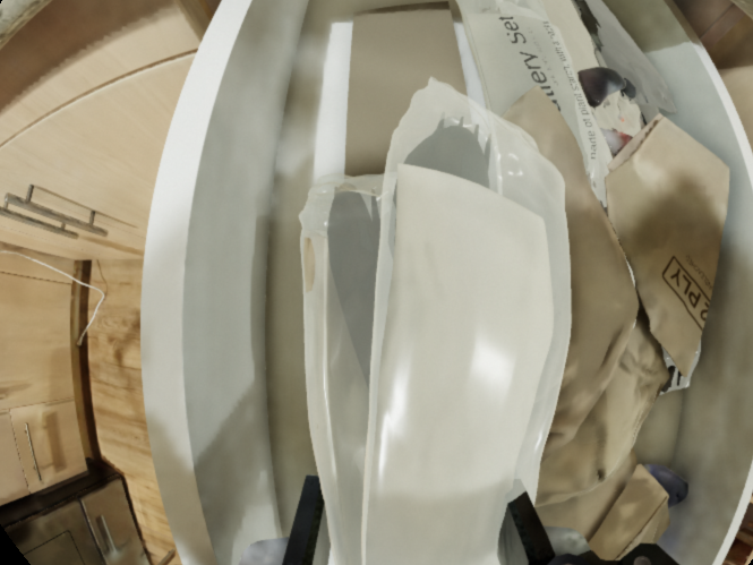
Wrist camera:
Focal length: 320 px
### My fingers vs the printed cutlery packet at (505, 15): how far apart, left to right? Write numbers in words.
Right: forty-seven millimetres

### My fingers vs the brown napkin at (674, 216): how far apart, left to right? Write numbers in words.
Right: one hundred seventeen millimetres

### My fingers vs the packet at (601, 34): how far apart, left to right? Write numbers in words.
Right: one hundred sixteen millimetres

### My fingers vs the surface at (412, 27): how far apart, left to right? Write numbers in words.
Right: four millimetres

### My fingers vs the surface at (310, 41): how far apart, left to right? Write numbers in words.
Left: fifty-one millimetres

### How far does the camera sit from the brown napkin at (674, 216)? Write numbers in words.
One hundred one millimetres

